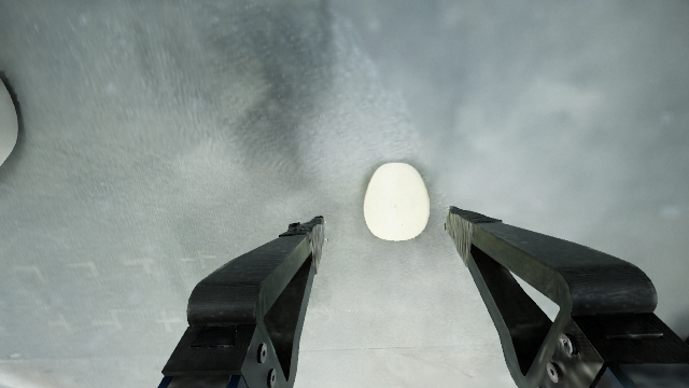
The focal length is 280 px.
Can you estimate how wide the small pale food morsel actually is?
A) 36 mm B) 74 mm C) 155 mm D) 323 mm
A
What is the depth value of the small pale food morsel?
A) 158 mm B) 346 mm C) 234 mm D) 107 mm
A
